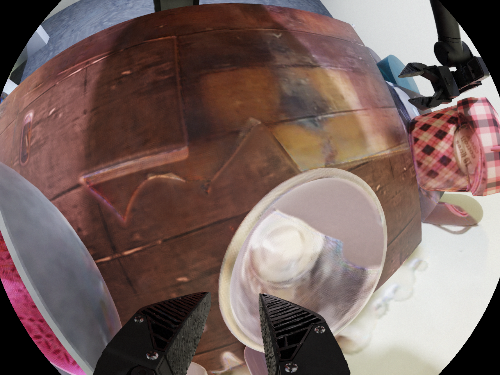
Operator: Exercise: find the lateral displacement from the fingertips to the surface at (345, 269).
Robot: right 5.0 inches
Operator: Exercise: find the lateral displacement from the fingertips to the surface at (292, 247).
Robot: right 2.5 inches
Operator: Exercise: find the lateral displacement from the fingertips to the surface at (354, 251).
Robot: right 5.3 inches
Operator: What advance is still needed to bring the fingertips level with the surface at (292, 247)?
Robot: roughly 4.1 inches
